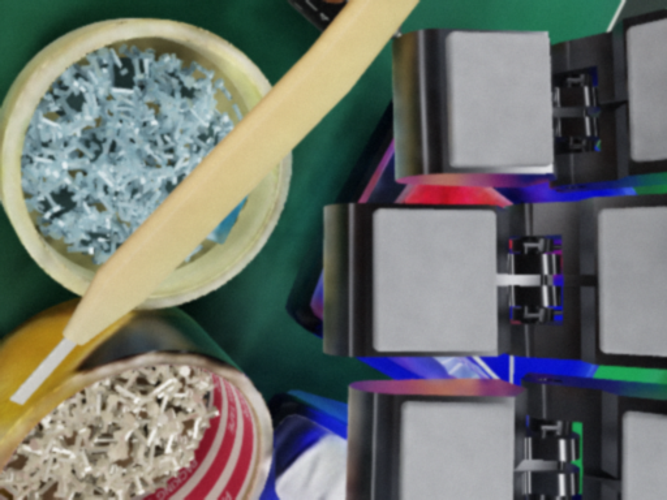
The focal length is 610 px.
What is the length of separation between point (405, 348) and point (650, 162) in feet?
0.195

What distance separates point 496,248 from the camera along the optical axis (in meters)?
0.116

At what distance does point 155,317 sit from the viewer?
18.7 cm

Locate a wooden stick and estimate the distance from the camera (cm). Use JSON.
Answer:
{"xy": [220, 173], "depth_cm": 12.2}

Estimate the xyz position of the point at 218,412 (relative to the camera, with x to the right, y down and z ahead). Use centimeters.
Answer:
(-4.1, 5.7, 21.8)

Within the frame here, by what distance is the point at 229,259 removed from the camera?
0.655 ft

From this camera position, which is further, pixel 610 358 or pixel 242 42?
pixel 242 42

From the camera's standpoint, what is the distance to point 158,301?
0.187 m

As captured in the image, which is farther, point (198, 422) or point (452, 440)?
point (198, 422)

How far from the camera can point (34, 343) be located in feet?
0.567

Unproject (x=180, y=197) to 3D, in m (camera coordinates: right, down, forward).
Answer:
(-0.030, -0.010, 0.122)

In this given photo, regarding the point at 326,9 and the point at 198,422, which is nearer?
the point at 326,9

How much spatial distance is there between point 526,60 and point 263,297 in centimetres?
14.0

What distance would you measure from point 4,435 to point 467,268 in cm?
11.7

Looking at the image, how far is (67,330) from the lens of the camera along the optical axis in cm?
12.7

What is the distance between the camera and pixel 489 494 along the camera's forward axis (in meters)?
0.107

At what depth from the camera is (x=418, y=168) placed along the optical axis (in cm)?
12.1

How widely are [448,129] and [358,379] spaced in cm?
17.4
